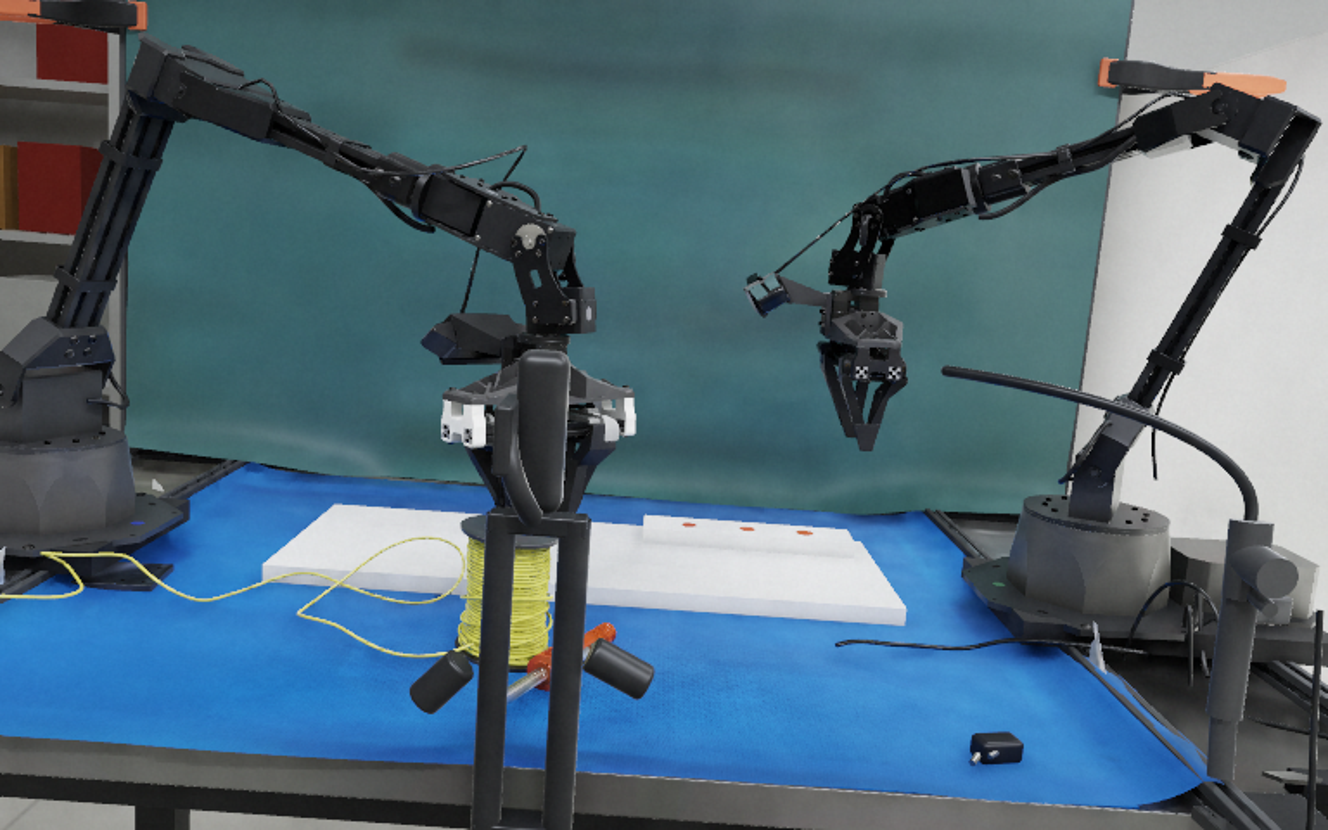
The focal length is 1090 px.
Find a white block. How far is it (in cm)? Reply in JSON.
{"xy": [789, 540], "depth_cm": 110.9}
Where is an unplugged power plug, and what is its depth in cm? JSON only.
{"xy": [986, 749], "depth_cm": 70.6}
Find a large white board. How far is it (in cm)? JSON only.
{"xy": [713, 576], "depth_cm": 101.6}
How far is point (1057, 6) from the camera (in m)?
1.291
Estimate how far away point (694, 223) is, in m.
1.329
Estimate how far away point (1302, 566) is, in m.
0.941
